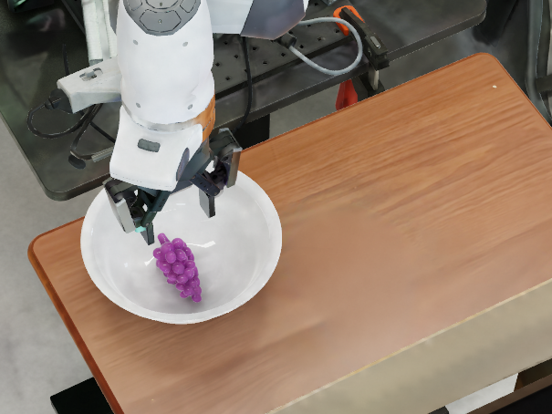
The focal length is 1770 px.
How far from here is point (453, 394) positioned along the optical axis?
75.24 inches

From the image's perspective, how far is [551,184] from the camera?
1.966m

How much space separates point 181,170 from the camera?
163.7 centimetres

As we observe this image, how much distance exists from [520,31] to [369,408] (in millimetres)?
998

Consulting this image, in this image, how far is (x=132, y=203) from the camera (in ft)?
5.682

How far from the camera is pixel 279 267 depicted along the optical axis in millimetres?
1896

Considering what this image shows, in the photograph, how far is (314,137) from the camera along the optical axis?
6.566 feet

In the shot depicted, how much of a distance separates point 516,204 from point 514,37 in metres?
0.723

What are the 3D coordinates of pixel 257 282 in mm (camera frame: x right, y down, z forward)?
(-19, 77, 1802)

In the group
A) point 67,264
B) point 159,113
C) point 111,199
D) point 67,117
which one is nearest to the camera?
point 159,113

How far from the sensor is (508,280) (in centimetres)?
189.0

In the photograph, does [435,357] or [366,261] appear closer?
[435,357]

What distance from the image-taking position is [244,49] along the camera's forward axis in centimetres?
211.0

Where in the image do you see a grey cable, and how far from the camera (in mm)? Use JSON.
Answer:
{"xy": [359, 47], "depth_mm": 2095}

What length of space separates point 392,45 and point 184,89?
23.69 inches

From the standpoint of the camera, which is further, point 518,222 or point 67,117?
point 67,117

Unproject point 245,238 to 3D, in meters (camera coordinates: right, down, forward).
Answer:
(-0.032, 0.034, 1.888)

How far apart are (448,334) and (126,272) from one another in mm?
381
